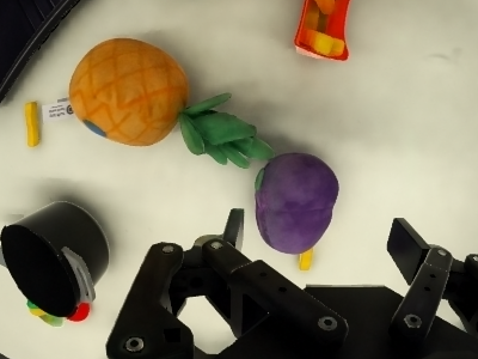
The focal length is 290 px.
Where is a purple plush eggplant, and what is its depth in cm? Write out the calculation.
Position in the image: (306, 204)
Edges: (279, 252), (305, 153)
Span in pixels = sqrt((305 - 279)^2 + (252 - 153)^2) = 102 px
Physical span: about 8.2 cm
Distance from the camera = focal length * physical span / span in pixels = 290 * 8.2 / 102 = 23.3 cm
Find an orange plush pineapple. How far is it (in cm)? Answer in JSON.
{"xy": [105, 84], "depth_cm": 16.2}
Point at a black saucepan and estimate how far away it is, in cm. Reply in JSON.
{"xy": [54, 271], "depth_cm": 29.6}
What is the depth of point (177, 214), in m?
0.29
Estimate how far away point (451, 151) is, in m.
0.25
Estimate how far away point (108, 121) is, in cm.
17.5
